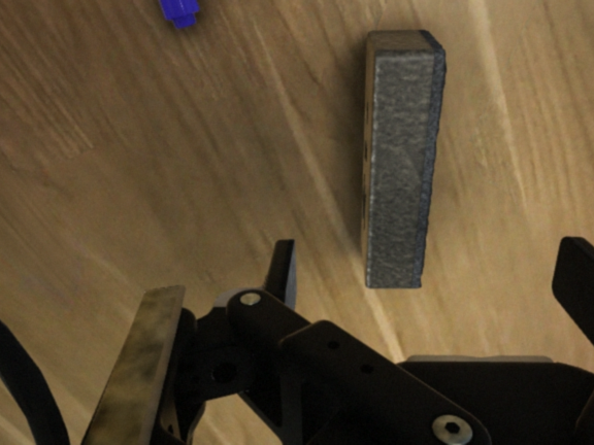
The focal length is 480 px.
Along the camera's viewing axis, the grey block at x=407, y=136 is 20.9 cm out.
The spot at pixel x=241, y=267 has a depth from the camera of 31.7 cm.
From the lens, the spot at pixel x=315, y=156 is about 27.2 cm away.
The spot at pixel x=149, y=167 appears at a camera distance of 28.3 cm.
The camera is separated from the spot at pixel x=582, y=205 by 27.7 cm.
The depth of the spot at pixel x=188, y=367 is 11.0 cm.
